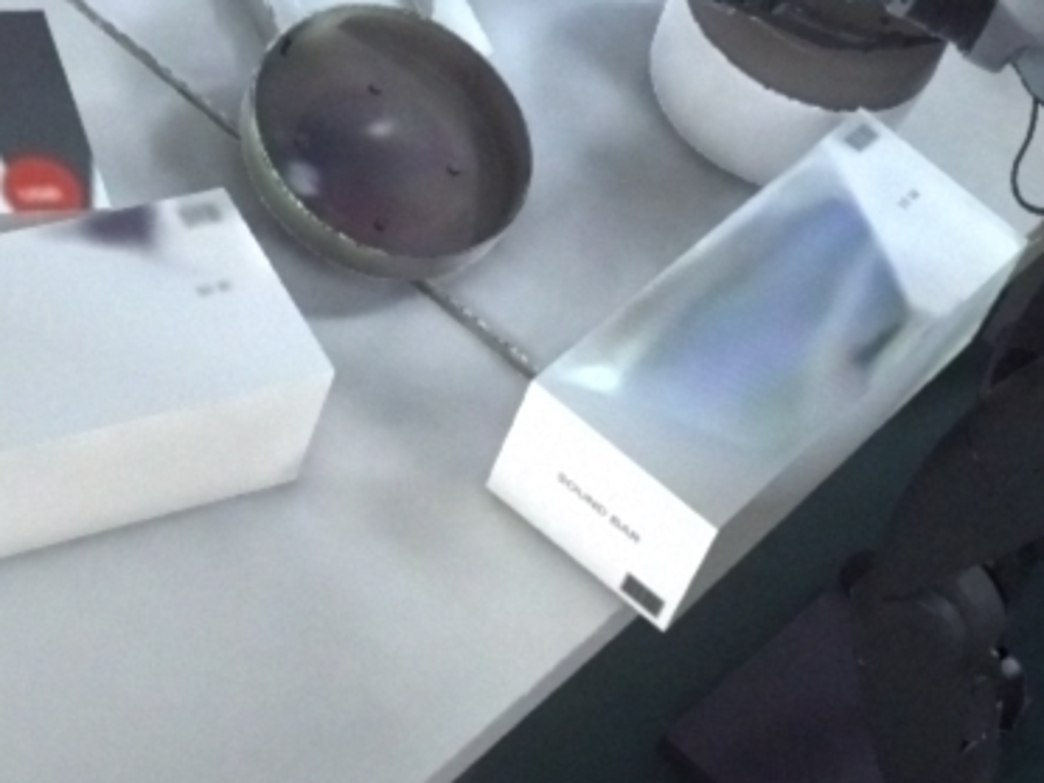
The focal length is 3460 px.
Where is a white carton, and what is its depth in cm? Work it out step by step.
Position in the image: (846, 245)
Opposite edges: (668, 268), (846, 457)
Apparent size = √((846 - 668)² + (457 - 268)²) = 260 px
Actual size ≈ 15.9 cm
Depth = focal length × actual size / apparent size = 3460 × 15.9 / 260 = 211.6 cm
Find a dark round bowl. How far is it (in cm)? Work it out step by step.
Position in the image: (343, 141)
Opposite edges: (260, 59), (510, 226)
Apparent size = √((510 - 260)² + (226 - 59)²) = 301 px
Actual size ≈ 17.6 cm
Depth = focal length × actual size / apparent size = 3460 × 17.6 / 301 = 202.3 cm
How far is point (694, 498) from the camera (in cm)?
191.5
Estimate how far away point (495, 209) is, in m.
2.098
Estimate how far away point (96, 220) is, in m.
1.866
